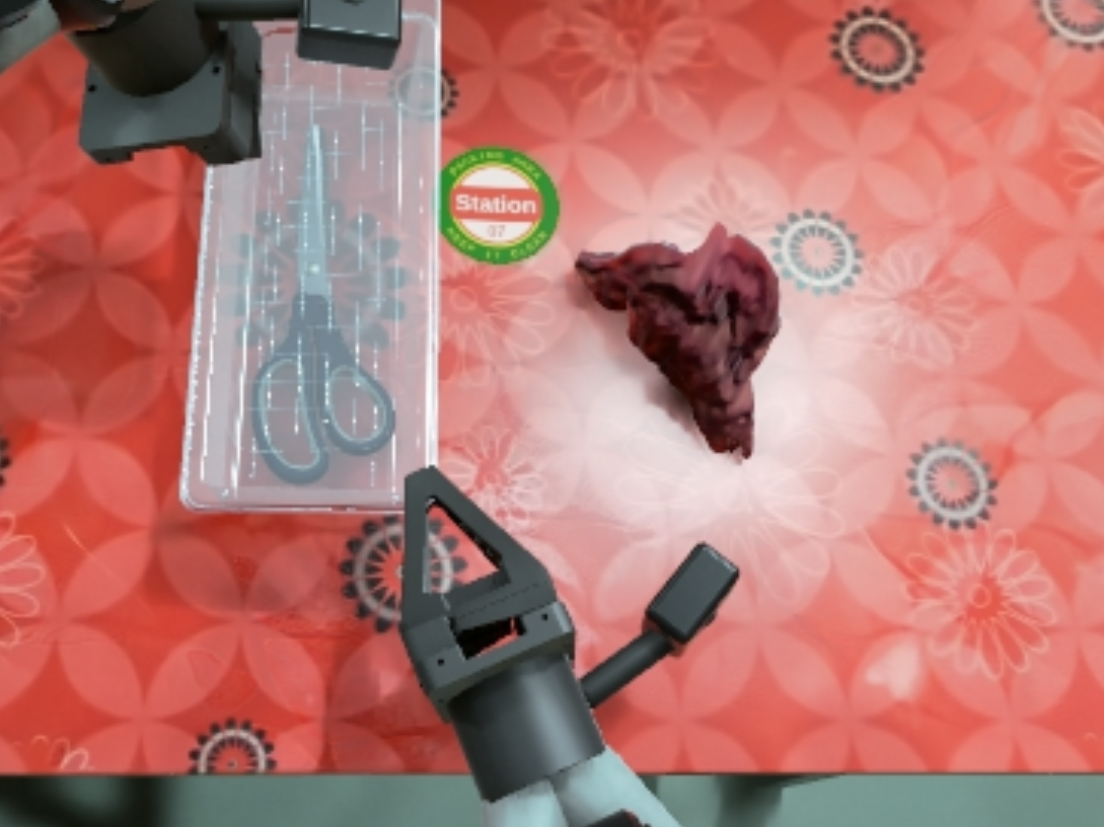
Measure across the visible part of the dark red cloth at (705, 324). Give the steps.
True span ~ 8.3 cm
Opposite edges: (654, 363), (775, 271)
Span in the image = sqrt((775 - 654)**2 + (363 - 271)**2) = 152 px
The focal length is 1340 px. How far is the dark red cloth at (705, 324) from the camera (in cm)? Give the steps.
Depth = focal length * true span / span in the image = 1340 * 8.3 / 152 = 73.2 cm
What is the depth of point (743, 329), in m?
0.728
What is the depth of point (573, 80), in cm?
81.1
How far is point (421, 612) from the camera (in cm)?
56.5
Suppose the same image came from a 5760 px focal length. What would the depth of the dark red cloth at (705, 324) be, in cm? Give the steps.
Depth = focal length * true span / span in the image = 5760 * 8.3 / 152 = 314.5 cm
